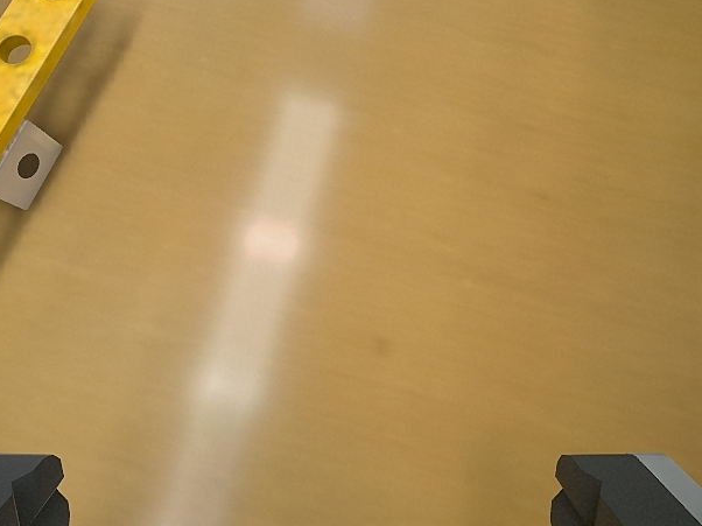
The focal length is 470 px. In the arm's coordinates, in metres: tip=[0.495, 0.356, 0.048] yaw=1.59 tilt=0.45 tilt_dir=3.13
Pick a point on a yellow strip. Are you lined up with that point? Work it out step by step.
Yellow strip: at (51, 36)
Spot straight below the gripper: (316, 404)
Error right in the image ≈ -0.095 m
Error up in the image ≈ 0.132 m
Image right, in the arm's axes = (cos(yaw), sin(yaw)) = (cos(1.59), sin(1.59)) = (-0.019, 1.000)
Image up, in the arm's axes = (-sin(yaw), cos(yaw)) = (-1.000, -0.019)
Move = error right × image right + error up × image up = -0.095 × (-0.019, 1.000) + 0.132 × (-1.000, -0.019) = (-0.130, -0.098) m
New position = tip + move = (0.495, 0.356) + (-0.130, -0.098) = (0.365, 0.258) m
Length of the move = √((-0.130)² + (-0.098)²) = 0.163 m
Lined up (within 0.02 m)? 0.163 ≥ 0.02, so no
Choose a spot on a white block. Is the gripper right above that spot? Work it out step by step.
White block: at (8, 176)
Spot straight below the gripper: (316, 404)
Error right in the image ≈ -0.112 m
Error up in the image ≈ 0.082 m
Image right, in the arm's axes = (cos(yaw), sin(yaw)) = (cos(1.59), sin(1.59)) = (-0.019, 1.000)
Image up, in the arm's axes = (-sin(yaw), cos(yaw)) = (-1.000, -0.019)
Move = error right × image right + error up × image up = -0.112 × (-0.019, 1.000) + 0.082 × (-1.000, -0.019) = (-0.080, -0.114) m
New position = tip + move = (0.495, 0.356) + (-0.080, -0.114) = (0.415, 0.242) m
Length of the move = √((-0.080)² + (-0.114)²) = 0.139 m
Lined up (within 0.02 m)? 0.139 ≥ 0.02, so no
